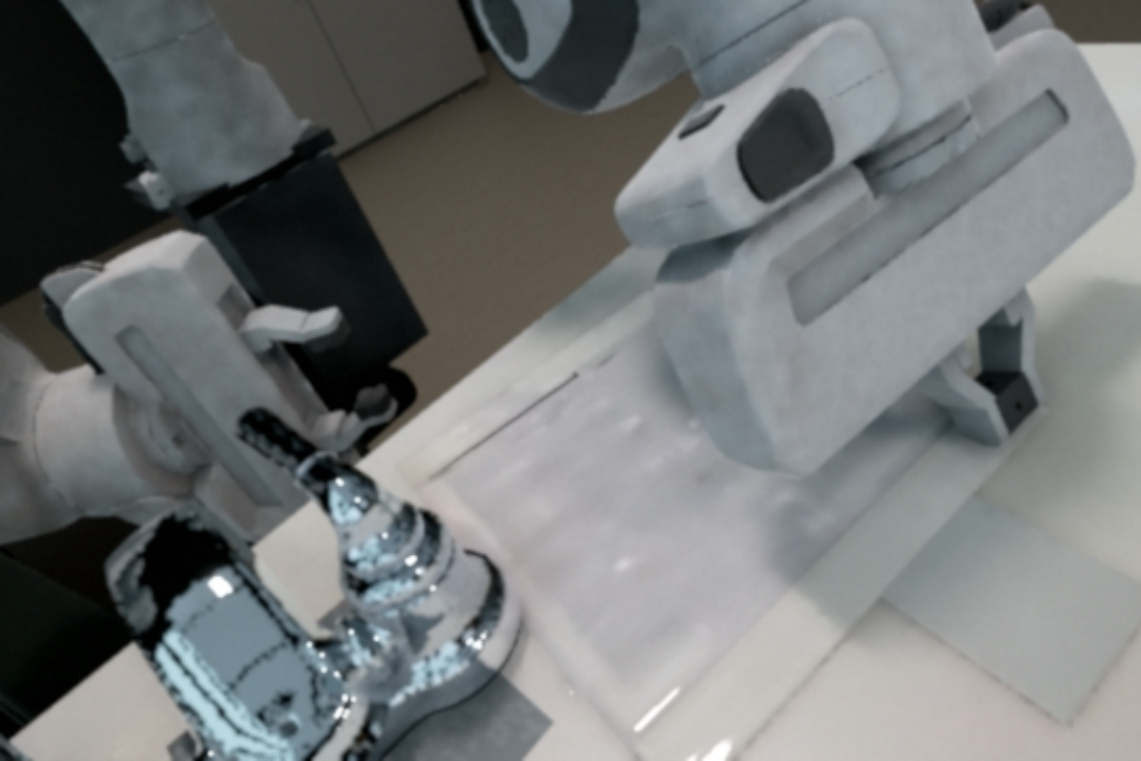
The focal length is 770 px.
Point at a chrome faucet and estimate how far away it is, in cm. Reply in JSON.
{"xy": [225, 669], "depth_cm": 23.3}
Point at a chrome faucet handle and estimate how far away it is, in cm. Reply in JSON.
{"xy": [403, 544], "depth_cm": 23.9}
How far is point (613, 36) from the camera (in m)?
0.263
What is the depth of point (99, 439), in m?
0.406
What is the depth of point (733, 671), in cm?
24.0
